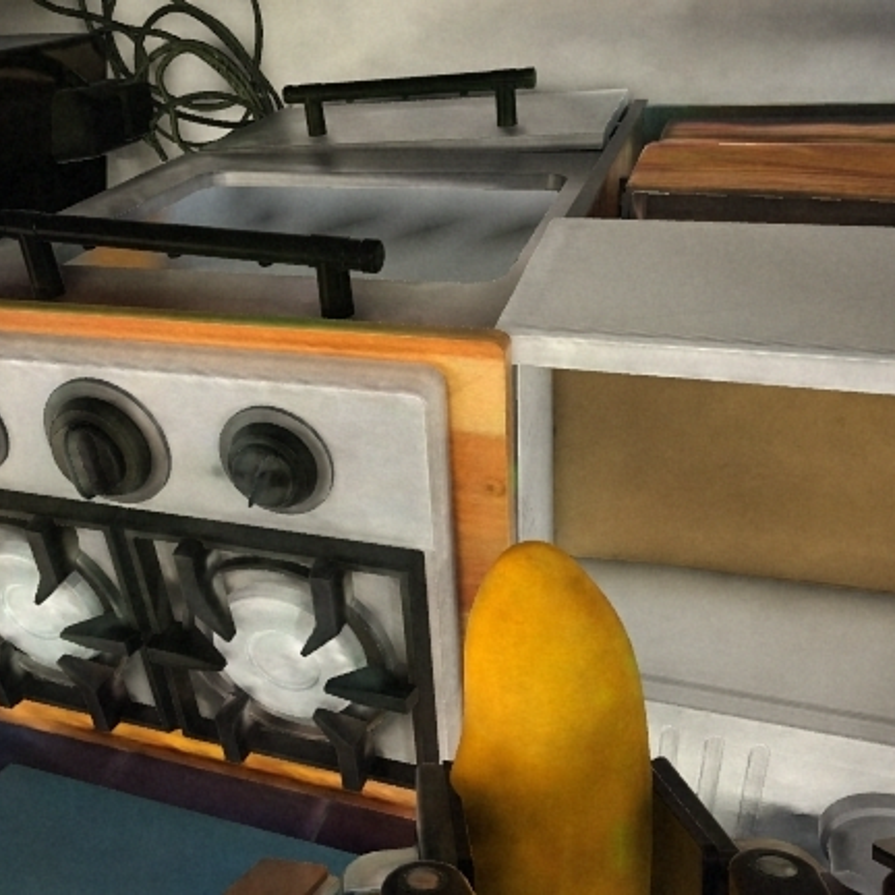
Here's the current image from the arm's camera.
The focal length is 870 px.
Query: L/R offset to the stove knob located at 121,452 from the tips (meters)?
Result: For the stove knob located at 121,452: 0.135 m to the left.
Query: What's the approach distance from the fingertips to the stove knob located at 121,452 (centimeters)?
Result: About 20.5 cm, forward only.
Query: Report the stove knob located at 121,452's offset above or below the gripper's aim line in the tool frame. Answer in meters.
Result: For the arm to point straight at the stove knob located at 121,452, its up/down shift in the gripper frame is 0.051 m up.
